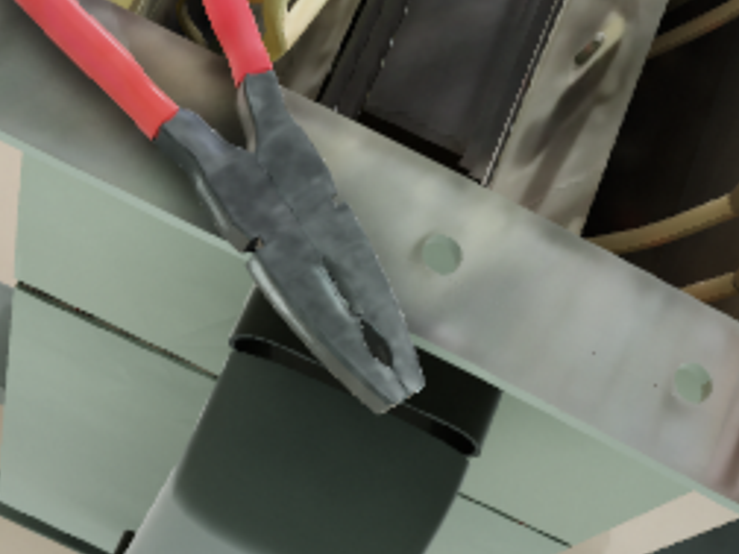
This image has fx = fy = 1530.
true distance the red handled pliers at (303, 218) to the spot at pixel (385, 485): 0.131 meters
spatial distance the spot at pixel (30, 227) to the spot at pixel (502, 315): 0.241 meters
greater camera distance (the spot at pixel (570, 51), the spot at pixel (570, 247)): the spot at pixel (570, 51)
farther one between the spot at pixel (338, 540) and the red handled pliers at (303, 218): the spot at pixel (338, 540)
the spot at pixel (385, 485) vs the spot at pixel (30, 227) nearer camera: the spot at pixel (385, 485)
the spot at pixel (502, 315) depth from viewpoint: 0.418 meters
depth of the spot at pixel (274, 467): 0.493 meters
